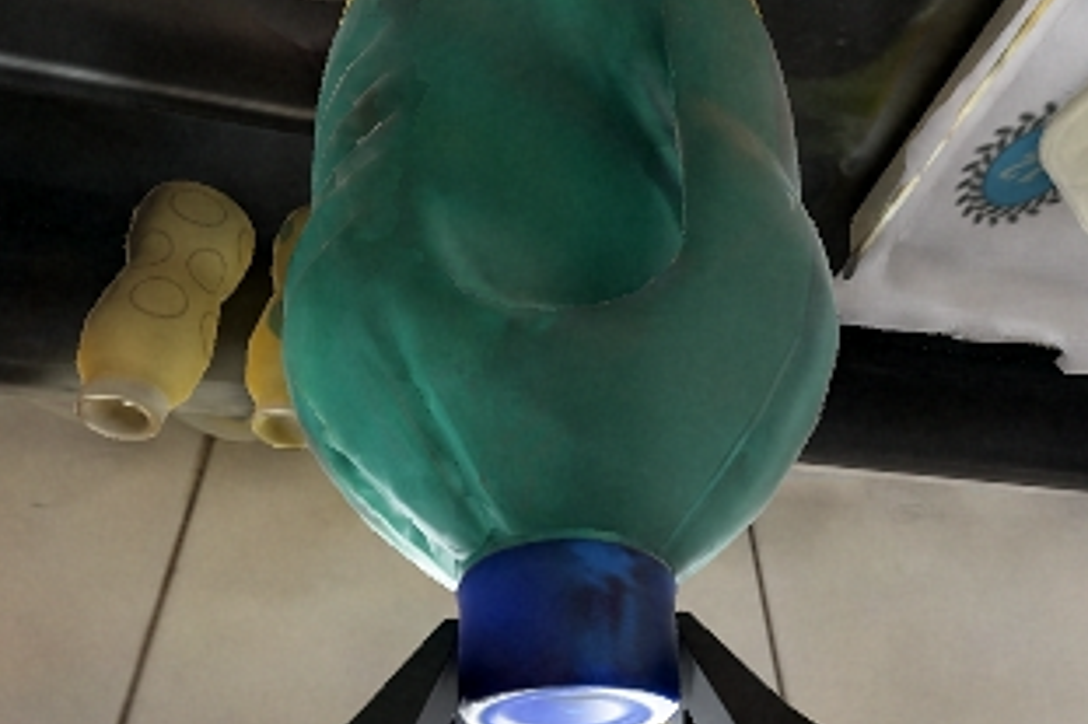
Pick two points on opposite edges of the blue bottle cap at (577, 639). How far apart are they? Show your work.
True size: about 3.1 cm
Edges: (458, 643), (678, 636)
Apparent size = sqrt((678 - 458)^2 + (643 - 636)^2) = 220 px
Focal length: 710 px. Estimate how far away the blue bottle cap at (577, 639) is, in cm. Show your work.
Depth = focal length * true size / apparent size = 710 * 3.1 / 220 = 10.0 cm
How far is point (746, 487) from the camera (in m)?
0.112
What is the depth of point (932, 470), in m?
0.463
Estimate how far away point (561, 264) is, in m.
0.113
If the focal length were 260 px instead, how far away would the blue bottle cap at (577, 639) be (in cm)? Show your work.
Depth = focal length * true size / apparent size = 260 * 3.1 / 220 = 3.7 cm
